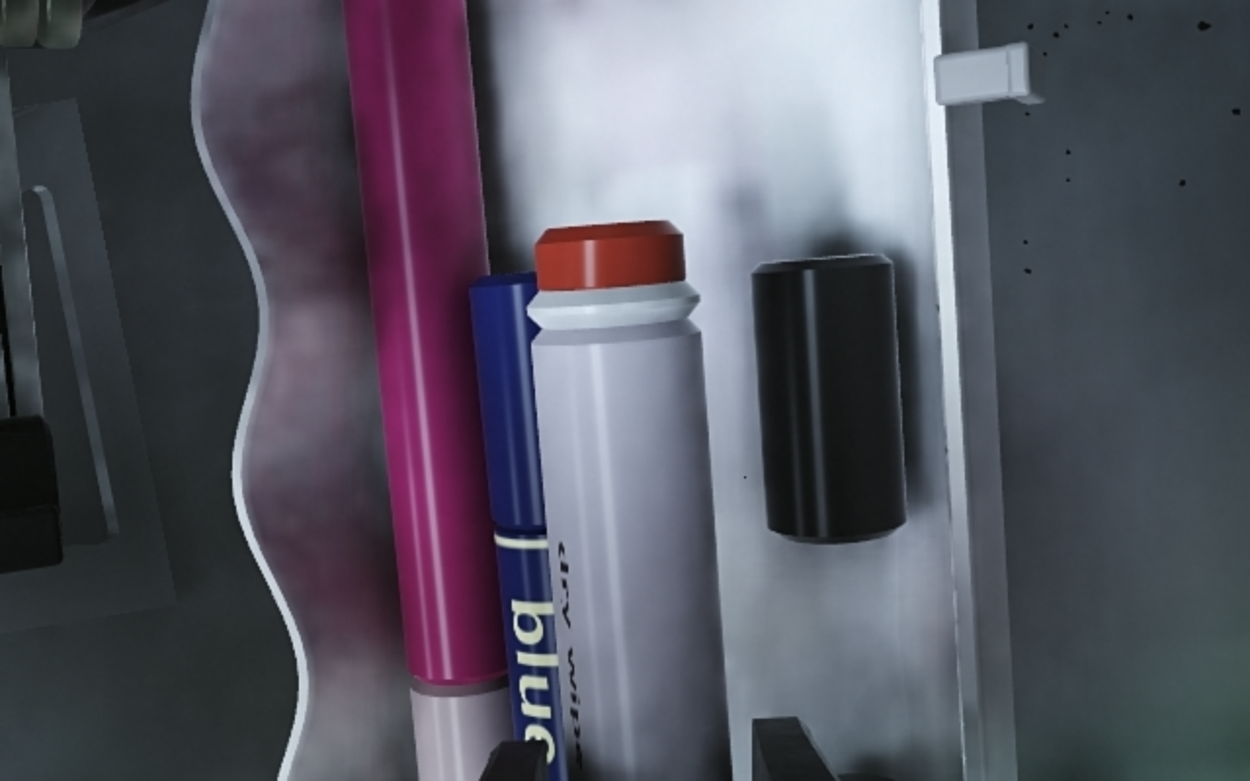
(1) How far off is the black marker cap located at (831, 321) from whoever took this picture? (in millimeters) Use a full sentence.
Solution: From the viewpoint of this photo, the black marker cap located at (831, 321) is 137 mm away.
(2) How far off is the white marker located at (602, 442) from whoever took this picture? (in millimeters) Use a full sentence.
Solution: From the viewpoint of this photo, the white marker located at (602, 442) is 110 mm away.
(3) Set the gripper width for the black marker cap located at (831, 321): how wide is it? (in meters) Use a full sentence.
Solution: The real width of the black marker cap located at (831, 321) is roughly 0.015 m.
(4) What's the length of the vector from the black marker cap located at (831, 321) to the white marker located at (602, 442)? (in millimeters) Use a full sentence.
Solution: Between the black marker cap located at (831, 321) and the white marker located at (602, 442), the distance is 37 mm.
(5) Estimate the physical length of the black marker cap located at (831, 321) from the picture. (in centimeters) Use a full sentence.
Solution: Measured end to end, the black marker cap located at (831, 321) is approximately 3.0 cm.
